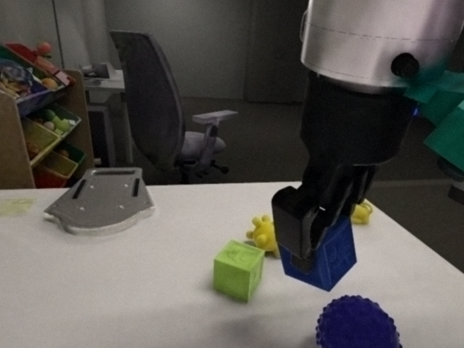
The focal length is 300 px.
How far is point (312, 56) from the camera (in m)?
0.178
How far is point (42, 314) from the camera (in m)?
0.364
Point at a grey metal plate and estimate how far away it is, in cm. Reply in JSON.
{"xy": [99, 206], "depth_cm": 57.0}
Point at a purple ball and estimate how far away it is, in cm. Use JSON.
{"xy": [353, 346], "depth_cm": 28.5}
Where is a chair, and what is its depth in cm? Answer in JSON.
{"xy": [154, 133], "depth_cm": 144.7}
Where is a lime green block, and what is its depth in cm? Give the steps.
Pixel: (245, 269)
Opposite edges: (229, 295), (246, 244)
Size in the image = √((246 - 229)² + (295 - 244)²) = 54 px
Real size ≈ 7.4 cm
Depth = focal length · real size / size in the image = 300 · 7.4 / 54 = 41.1 cm
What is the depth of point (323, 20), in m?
0.164
